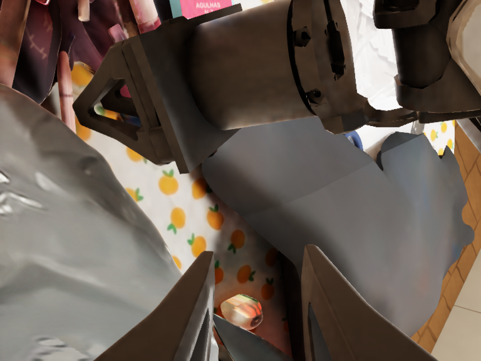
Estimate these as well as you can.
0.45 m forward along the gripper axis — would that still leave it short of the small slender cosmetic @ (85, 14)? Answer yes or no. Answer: No.
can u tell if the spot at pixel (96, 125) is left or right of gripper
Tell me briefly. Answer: Left, as far as I can tell.
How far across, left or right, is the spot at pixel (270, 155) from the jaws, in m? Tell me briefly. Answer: My estimate is 0.013 m to the right.
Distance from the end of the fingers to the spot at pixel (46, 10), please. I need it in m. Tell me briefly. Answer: Close to 0.231 m.
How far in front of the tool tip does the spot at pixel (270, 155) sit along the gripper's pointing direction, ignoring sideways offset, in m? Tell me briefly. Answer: I'd say 0.243 m.
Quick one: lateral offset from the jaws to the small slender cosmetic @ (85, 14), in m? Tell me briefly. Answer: That's 0.112 m to the left.
